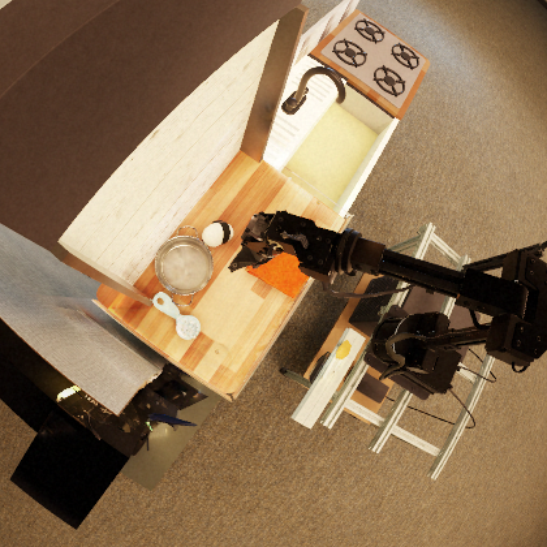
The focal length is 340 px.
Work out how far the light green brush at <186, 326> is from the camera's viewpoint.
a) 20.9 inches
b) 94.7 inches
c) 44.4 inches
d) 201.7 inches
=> a
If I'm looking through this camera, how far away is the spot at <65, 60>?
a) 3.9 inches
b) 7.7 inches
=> a
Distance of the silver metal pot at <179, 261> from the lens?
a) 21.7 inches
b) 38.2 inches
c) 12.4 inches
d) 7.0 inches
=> a
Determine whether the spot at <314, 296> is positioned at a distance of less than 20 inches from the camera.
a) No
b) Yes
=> a
